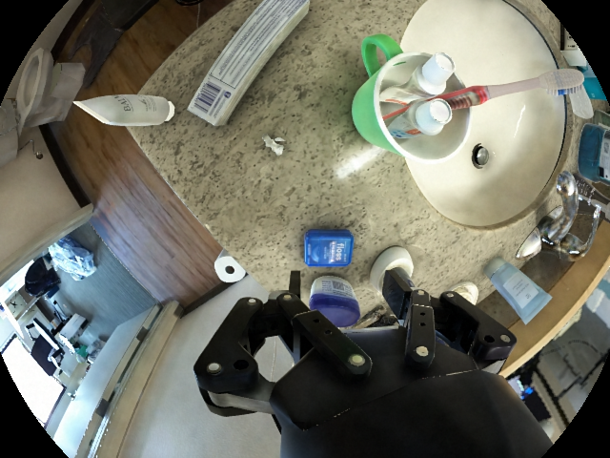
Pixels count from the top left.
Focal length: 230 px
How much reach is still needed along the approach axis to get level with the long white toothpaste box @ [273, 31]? 0.013 m
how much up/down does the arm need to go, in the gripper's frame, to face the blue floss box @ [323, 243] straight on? Up 0.009 m
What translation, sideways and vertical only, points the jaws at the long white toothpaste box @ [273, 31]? Left 0.055 m; up 0.204 m
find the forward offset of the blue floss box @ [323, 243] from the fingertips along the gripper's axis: 0.067 m
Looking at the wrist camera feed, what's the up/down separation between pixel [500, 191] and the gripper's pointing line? Up 0.075 m
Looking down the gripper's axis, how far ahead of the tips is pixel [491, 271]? 0.075 m
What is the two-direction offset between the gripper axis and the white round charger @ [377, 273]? Right 0.055 m; down 0.029 m
